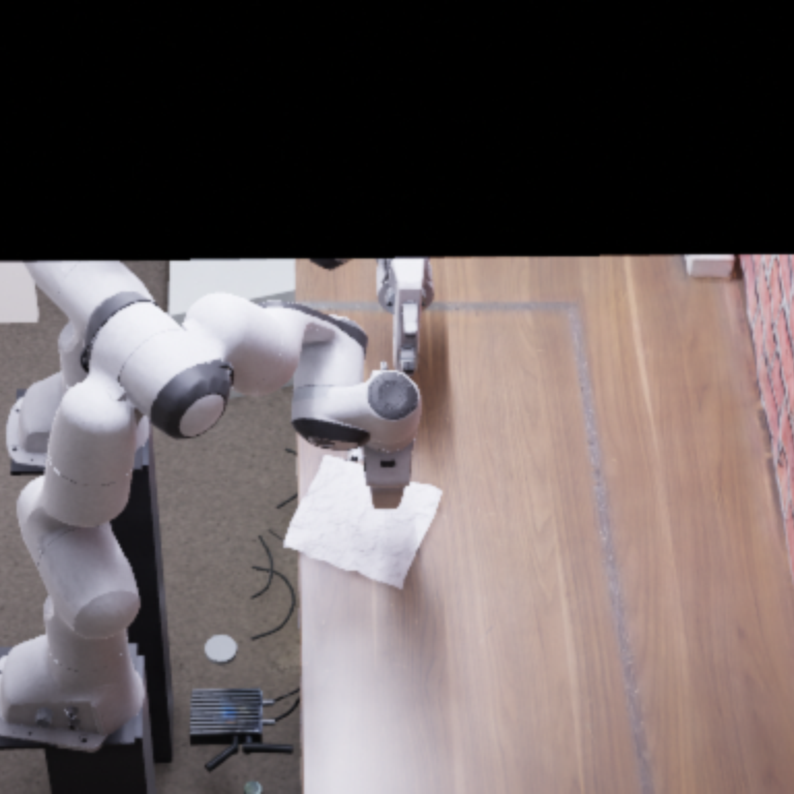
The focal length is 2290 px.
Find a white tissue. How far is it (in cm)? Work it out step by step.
Position in the image: (340, 513)
Endpoints: (303, 498), (421, 539)
Span in the image = sqrt((421 - 303)^2 + (539 - 498)^2) = 125 px
Actual span ≈ 19.6 cm
Distance from the camera = focal length * actual span / span in the image = 2290 * 19.6 / 125 = 359.1 cm
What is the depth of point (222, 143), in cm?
171.4
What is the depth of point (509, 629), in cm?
337.0
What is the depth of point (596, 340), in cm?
375.3
